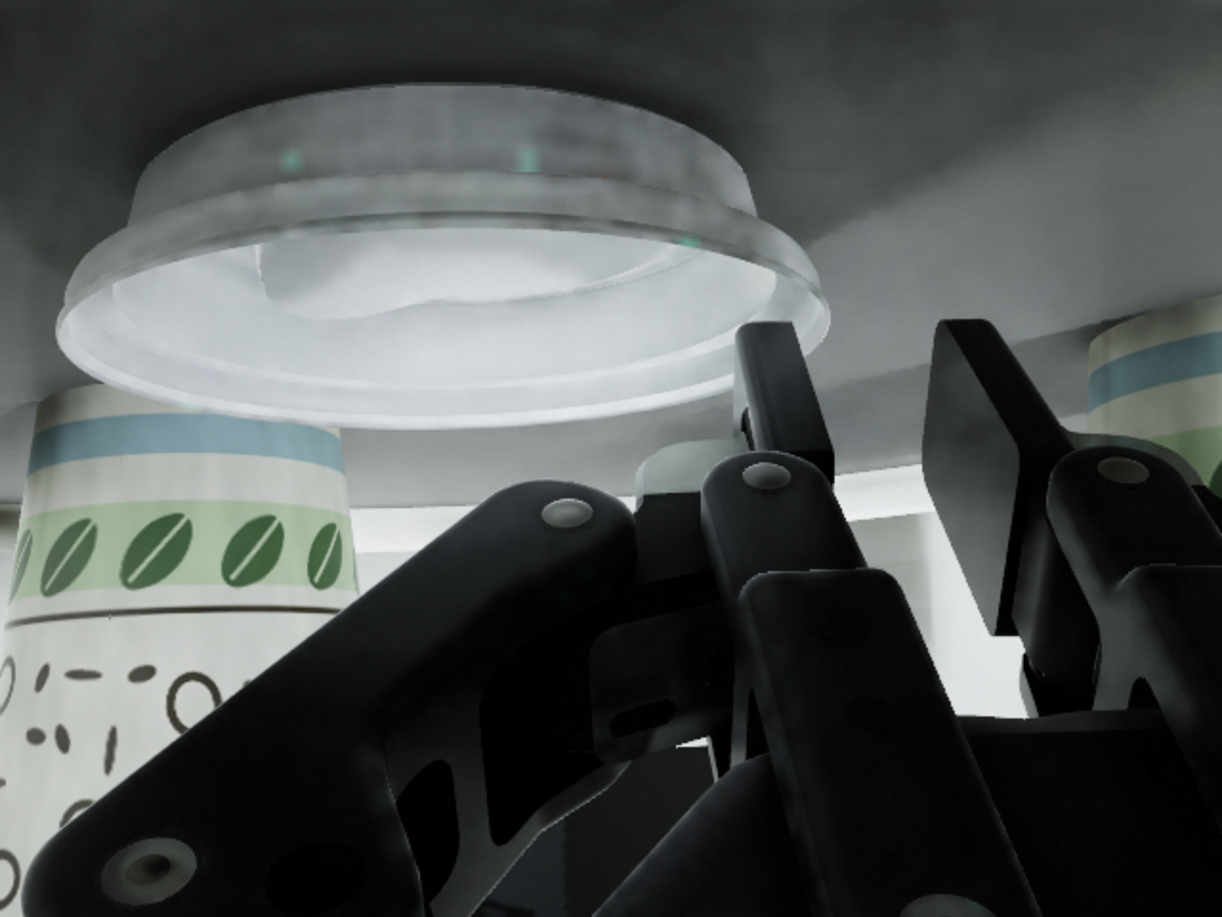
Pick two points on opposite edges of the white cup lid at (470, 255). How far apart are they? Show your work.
Real size ≈ 7.6 cm
Endpoints: (84, 255), (807, 255)
Size in pixels = 807 − 84 = 723 px
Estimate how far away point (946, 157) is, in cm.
16.5
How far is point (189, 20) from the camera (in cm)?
12.4
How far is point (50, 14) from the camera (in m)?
0.12
